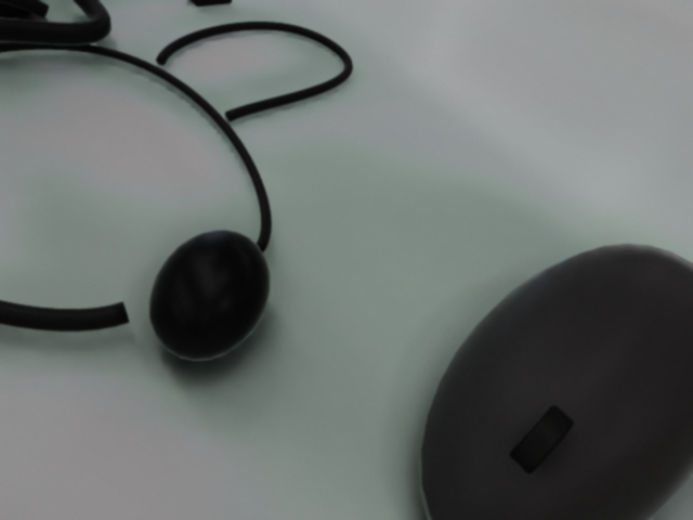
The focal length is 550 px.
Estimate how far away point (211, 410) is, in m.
0.140
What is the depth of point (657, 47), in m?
0.394
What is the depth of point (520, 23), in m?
0.375
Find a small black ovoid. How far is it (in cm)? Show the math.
Pixel: (210, 303)
Endpoints: (161, 343), (258, 245)
Span in pixels = sqrt((258 - 161)^2 + (343 - 245)^2) = 138 px
Actual span ≈ 3.6 cm
Depth = focal length * actual span / span in pixels = 550 * 3.6 / 138 = 14.3 cm
